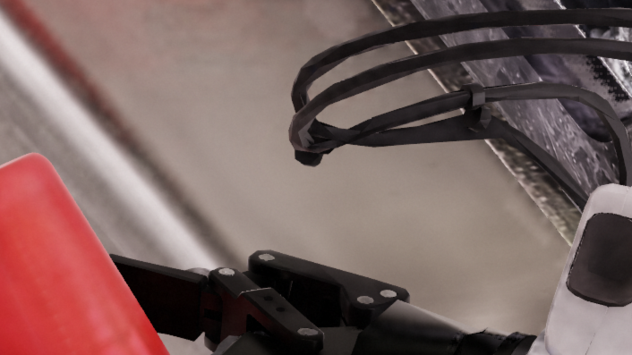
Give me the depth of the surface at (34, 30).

Approximately 152 cm.

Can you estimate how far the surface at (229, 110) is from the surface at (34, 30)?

Approximately 7 cm.

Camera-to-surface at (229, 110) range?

Approximately 153 cm.

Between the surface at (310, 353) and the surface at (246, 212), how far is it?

Approximately 15 cm.

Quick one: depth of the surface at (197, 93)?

Approximately 153 cm.

